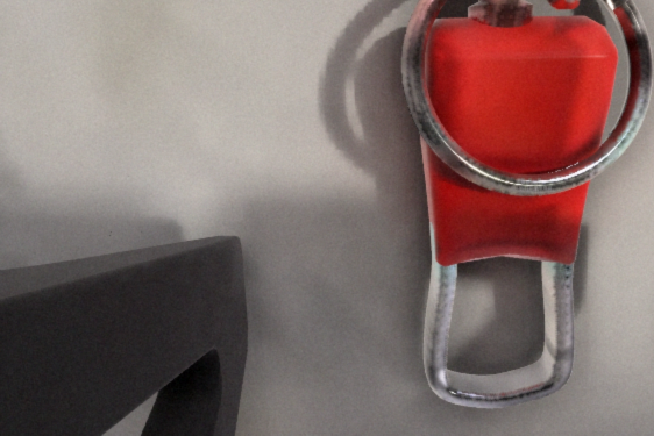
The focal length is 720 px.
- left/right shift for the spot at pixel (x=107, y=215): Left: 5 cm.
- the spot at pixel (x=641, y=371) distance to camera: 11 cm.
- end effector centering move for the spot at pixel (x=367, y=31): Left: 1 cm, up: 3 cm.
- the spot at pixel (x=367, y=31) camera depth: 9 cm.
